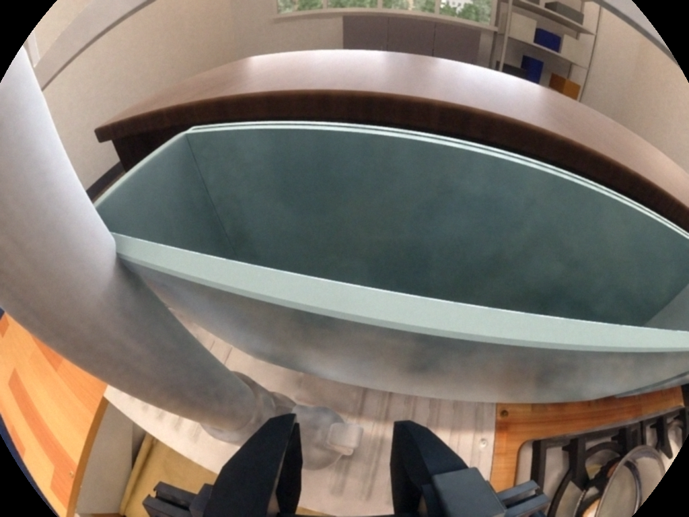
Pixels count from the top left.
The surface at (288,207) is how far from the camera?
The camera sees the surface at (288,207) at a depth of 8.6 cm.
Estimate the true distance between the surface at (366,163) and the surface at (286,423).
The vector from the surface at (366,163) to the surface at (286,423) has a length of 8.0 cm.
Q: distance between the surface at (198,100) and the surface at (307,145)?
The 3D distance between the surface at (198,100) and the surface at (307,145) comes to 21.0 cm.
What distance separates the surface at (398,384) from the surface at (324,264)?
The segment joining the surface at (398,384) and the surface at (324,264) has a length of 5.5 cm.
